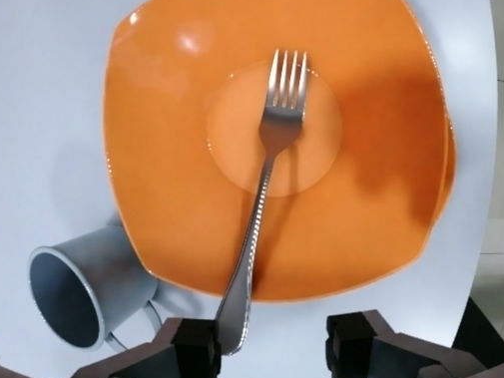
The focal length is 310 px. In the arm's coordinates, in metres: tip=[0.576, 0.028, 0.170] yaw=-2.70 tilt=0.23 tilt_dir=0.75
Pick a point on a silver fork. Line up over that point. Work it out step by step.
Silver fork: at (238, 300)
Where the gripper would land: (304, 237)
Error right in the picture ≈ -0.035 m
Error up in the picture ≈ -0.030 m
Picture right, in the arm's axes = (cos(yaw), sin(yaw)) = (cos(-2.70), sin(-2.70)) = (-0.904, -0.427)
Picture up, in the arm's axes = (-sin(yaw), cos(yaw)) = (0.427, -0.904)
Move = error right * picture right + error up * picture up = -0.035 * (-0.904, -0.427) + (-0.030) * (0.427, -0.904) = (0.019, 0.042) m
Target = tip + move = (0.576, 0.028) + (0.019, 0.042) = (0.595, 0.070) m
Length of the move = sqrt(0.019^2 + 0.042^2) = 0.046 m
Lined up to begin with (within 0.02 m)? 0.046 >= 0.02, so no
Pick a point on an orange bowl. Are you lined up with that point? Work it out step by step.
Orange bowl: at (361, 215)
Where the gripper would land: (304, 237)
Error right in the picture ≈ 0.034 m
Error up in the picture ≈ 0.015 m
Picture right, in the arm's axes = (cos(yaw), sin(yaw)) = (cos(-2.70), sin(-2.70)) = (-0.904, -0.427)
Picture up, in the arm's axes = (-sin(yaw), cos(yaw)) = (0.427, -0.904)
Move = error right * picture right + error up * picture up = 0.034 * (-0.904, -0.427) + 0.015 * (0.427, -0.904) = (-0.024, -0.028) m
Target = tip + move = (0.576, 0.028) + (-0.024, -0.028) = (0.552, 0.000) m
Length of the move = sqrt((-0.024)^2 + (-0.028)^2) = 0.037 m
Lined up (within 0.02 m)? 0.037 >= 0.02, so no
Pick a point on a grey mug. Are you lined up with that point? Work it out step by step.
Grey mug: at (60, 277)
Where the gripper would land: (304, 237)
Error right in the picture ≈ -0.210 m
Error up in the picture ≈ -0.049 m
Picture right, in the arm's axes = (cos(yaw), sin(yaw)) = (cos(-2.70), sin(-2.70)) = (-0.904, -0.427)
Picture up, in the arm's axes = (-sin(yaw), cos(yaw)) = (0.427, -0.904)
Move = error right * picture right + error up * picture up = -0.210 * (-0.904, -0.427) + (-0.049) * (0.427, -0.904) = (0.169, 0.134) m
Target = tip + move = (0.576, 0.028) + (0.169, 0.134) = (0.745, 0.162) m
Length of the move = sqrt(0.169^2 + 0.134^2) = 0.216 m
Lined up (within 0.02 m)? 0.216 >= 0.02, so no
